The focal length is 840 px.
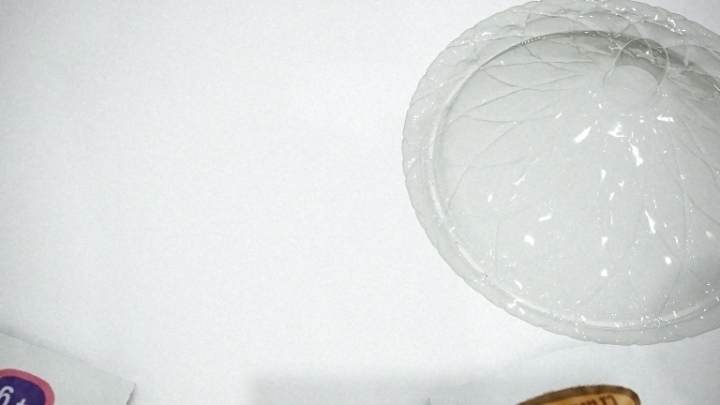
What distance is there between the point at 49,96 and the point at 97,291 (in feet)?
0.253

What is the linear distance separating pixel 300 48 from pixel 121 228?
0.088 m

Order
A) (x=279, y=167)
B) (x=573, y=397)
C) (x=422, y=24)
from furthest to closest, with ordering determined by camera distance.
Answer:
(x=422, y=24)
(x=279, y=167)
(x=573, y=397)

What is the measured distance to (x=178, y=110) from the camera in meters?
0.286

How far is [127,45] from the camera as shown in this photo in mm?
299

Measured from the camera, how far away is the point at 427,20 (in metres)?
0.301

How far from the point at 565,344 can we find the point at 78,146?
169 mm

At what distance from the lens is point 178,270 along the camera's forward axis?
258 millimetres

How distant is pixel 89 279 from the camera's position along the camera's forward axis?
0.845ft

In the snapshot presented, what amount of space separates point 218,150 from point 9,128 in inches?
2.84

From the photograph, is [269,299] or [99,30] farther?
[99,30]

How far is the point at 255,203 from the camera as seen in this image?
268mm

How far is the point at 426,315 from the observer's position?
0.249 m

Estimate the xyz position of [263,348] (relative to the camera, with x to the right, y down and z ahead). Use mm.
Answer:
(-28, 43, 246)

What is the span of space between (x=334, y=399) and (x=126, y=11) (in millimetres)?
163

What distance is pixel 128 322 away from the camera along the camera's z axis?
0.251 meters

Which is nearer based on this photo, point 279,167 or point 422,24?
point 279,167

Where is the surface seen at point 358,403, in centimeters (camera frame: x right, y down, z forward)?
(0.0, 5.7, 23.8)

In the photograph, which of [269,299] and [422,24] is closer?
[269,299]

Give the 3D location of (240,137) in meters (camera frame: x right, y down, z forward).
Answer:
(-0.040, -0.022, 0.280)

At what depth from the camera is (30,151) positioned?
28.0cm

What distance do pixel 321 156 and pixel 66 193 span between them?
8.3 centimetres

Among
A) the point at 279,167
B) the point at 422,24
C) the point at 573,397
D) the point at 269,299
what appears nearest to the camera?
the point at 573,397
